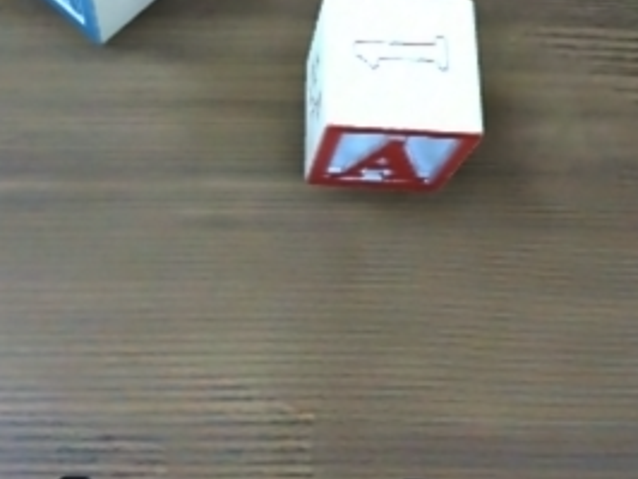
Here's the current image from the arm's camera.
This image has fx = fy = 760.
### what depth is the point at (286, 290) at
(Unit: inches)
6.3 inches

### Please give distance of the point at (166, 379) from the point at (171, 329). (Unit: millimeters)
10 millimeters

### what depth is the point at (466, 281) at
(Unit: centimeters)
16.7 centimeters

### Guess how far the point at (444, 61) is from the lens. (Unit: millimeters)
148 millimeters

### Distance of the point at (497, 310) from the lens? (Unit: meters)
0.166 meters

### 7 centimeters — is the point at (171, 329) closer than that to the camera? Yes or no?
no

